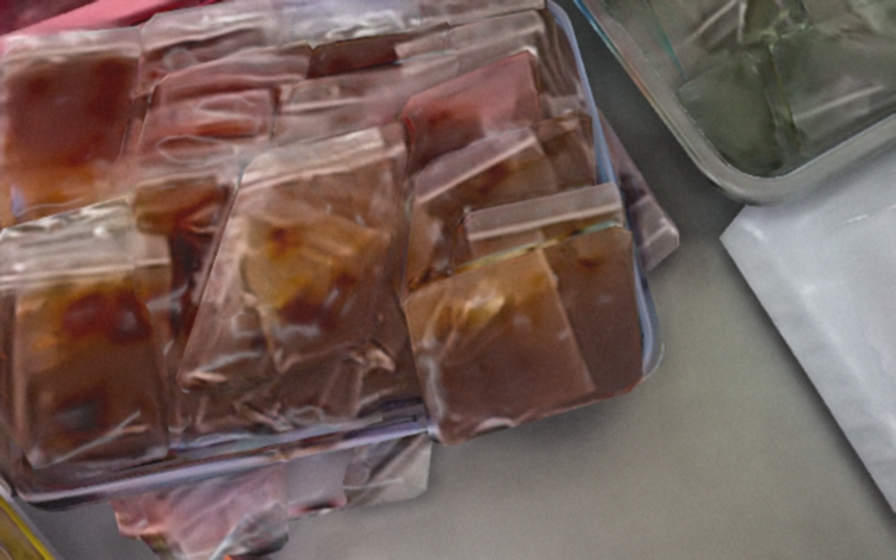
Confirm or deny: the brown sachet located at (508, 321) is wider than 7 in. No.
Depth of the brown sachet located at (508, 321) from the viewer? 13.0 in.
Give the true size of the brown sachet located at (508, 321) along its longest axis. 3.9 in.
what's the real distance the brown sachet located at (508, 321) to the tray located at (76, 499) 7.9 in.
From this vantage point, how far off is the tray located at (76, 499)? 12.9 in.
